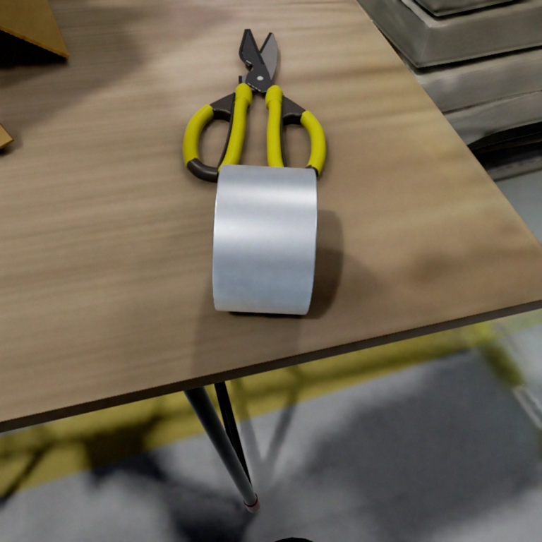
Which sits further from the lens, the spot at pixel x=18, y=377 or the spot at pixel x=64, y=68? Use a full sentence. For the spot at pixel x=64, y=68 versus the spot at pixel x=18, y=377, the deeper object is the spot at pixel x=64, y=68.
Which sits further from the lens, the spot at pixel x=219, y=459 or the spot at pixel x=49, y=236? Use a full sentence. For the spot at pixel x=49, y=236 versus the spot at pixel x=219, y=459, the deeper object is the spot at pixel x=219, y=459.
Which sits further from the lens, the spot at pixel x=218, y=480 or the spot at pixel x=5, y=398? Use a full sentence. For the spot at pixel x=5, y=398 versus the spot at pixel x=218, y=480, the deeper object is the spot at pixel x=218, y=480.
